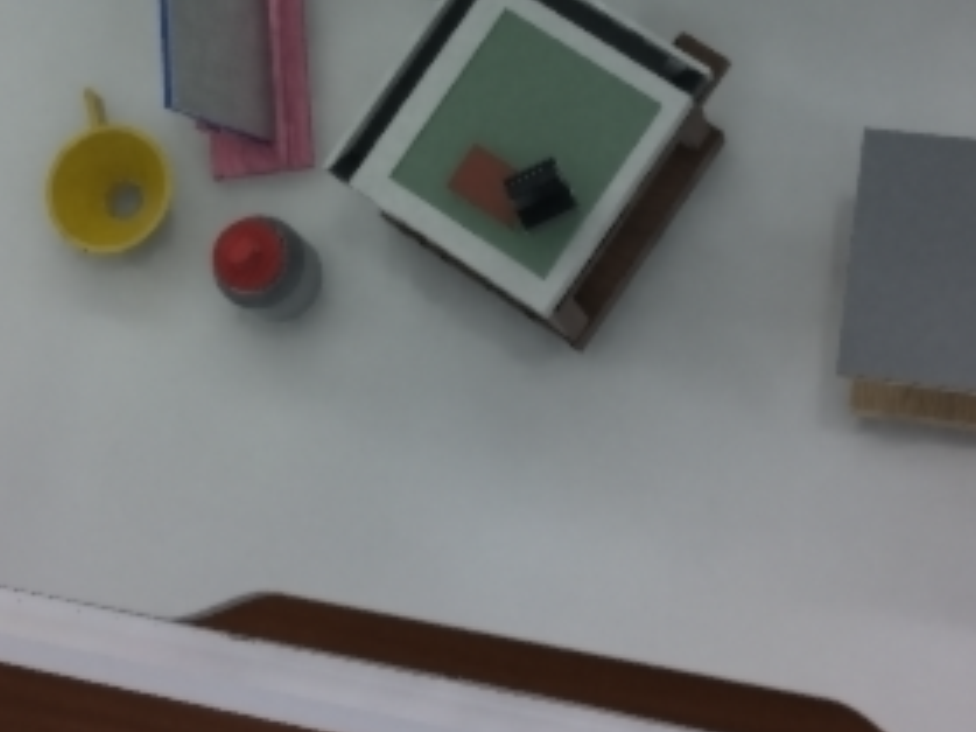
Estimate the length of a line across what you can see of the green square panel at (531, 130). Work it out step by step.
Physical size ~ 10.4 cm
Opposite edges: (466, 230), (581, 56)
Size in the image = sqrt((581 - 466)**2 + (230 - 56)**2) = 209 px
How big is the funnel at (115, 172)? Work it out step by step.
Physical size ~ 7.2 cm
Opposite edges: (82, 248), (134, 130)
Size in the image = sqrt((134 - 82)**2 + (248 - 130)**2) = 129 px
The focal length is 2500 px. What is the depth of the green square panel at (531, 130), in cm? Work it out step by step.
Depth = focal length * physical size / size in the image = 2500 * 10.4 / 209 = 124.4 cm
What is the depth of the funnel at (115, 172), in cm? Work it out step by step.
Depth = focal length * physical size / size in the image = 2500 * 7.2 / 129 = 139.5 cm
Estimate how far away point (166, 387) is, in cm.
139.8
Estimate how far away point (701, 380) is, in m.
1.33
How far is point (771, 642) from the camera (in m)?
1.28
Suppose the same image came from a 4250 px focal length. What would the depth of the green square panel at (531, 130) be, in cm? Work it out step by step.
Depth = focal length * physical size / size in the image = 4250 * 10.4 / 209 = 211.5 cm
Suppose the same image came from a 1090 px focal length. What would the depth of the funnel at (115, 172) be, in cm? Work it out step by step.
Depth = focal length * physical size / size in the image = 1090 * 7.2 / 129 = 60.8 cm
